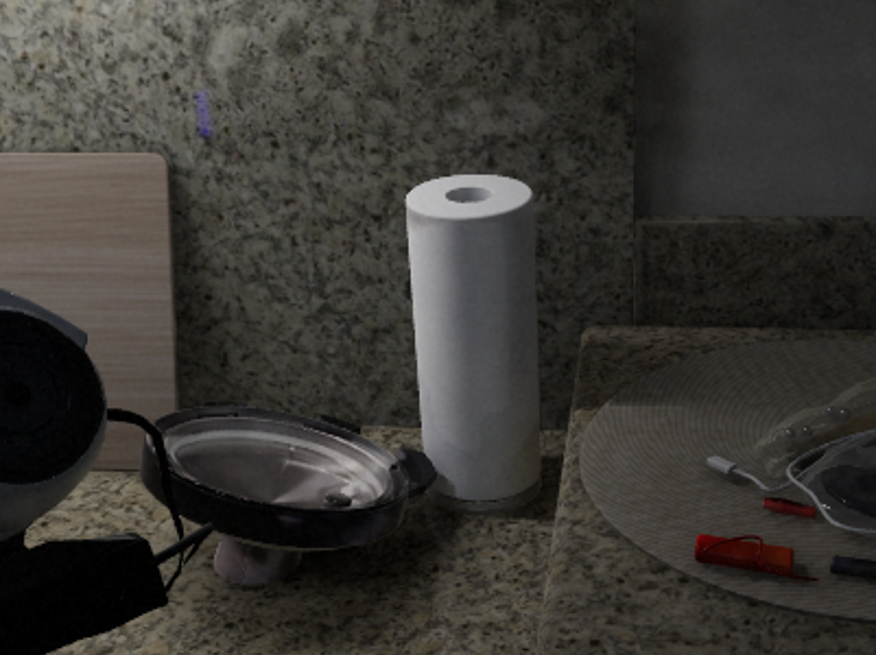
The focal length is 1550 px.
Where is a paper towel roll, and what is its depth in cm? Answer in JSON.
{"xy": [457, 350], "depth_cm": 132.3}
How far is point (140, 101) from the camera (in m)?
1.414
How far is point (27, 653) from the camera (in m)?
0.751
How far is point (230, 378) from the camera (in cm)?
155.4
